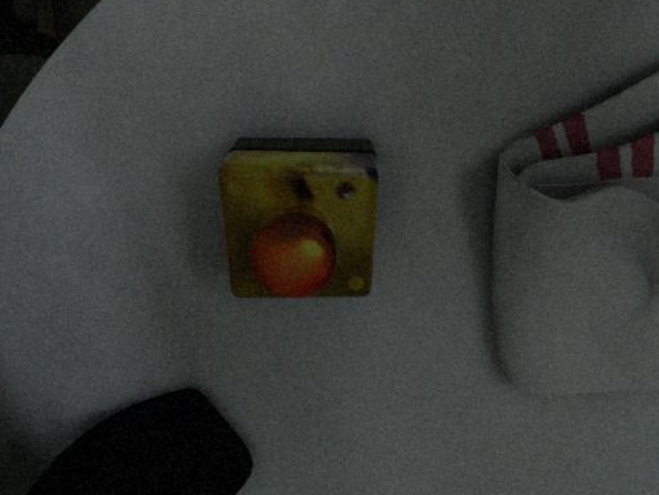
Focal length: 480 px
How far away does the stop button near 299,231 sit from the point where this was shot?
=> approximately 195 mm
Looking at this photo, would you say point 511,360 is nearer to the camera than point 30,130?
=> no
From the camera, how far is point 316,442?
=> approximately 366 mm
